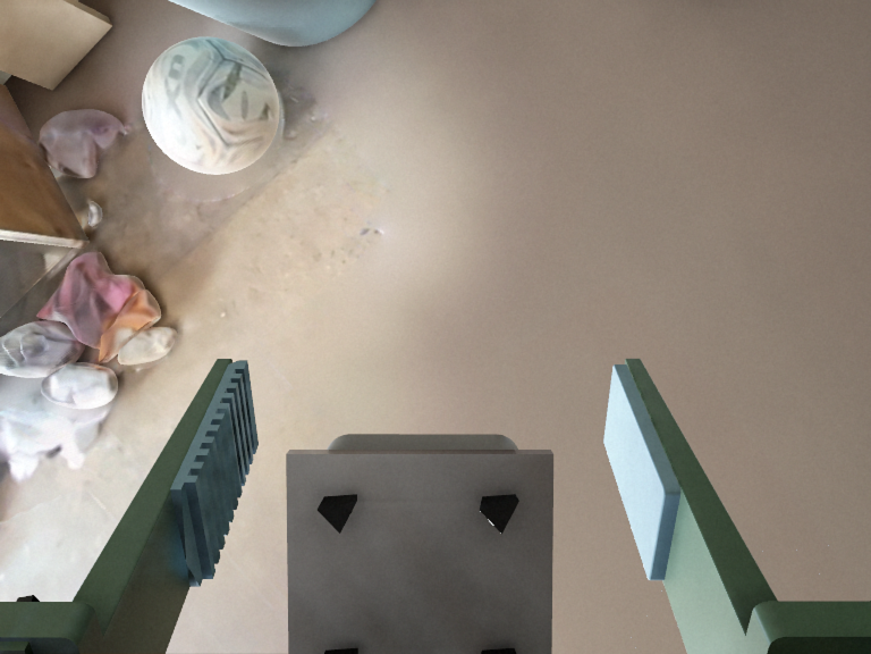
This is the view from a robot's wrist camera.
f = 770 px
To grasp the pale mauve rag near <59, 140>, the gripper must open about eleven centimetres.
The length of the white rag near <68, 390> is about fourteen centimetres.
From the lens, the orange rag near <130, 326> is about one hundred thirty-one centimetres away.
The true width of the white rag near <68, 390> is eight centimetres.
